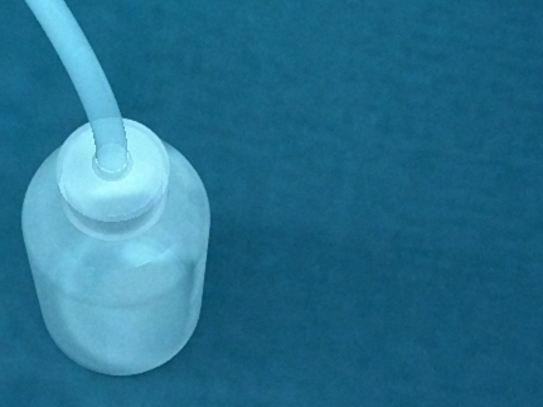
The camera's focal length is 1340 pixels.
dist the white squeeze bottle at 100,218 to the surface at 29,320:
11 cm.
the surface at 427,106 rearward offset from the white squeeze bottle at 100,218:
14 cm.
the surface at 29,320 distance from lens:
42 cm.
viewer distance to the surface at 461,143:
45 cm.
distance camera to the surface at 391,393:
42 cm.
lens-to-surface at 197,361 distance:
42 cm.
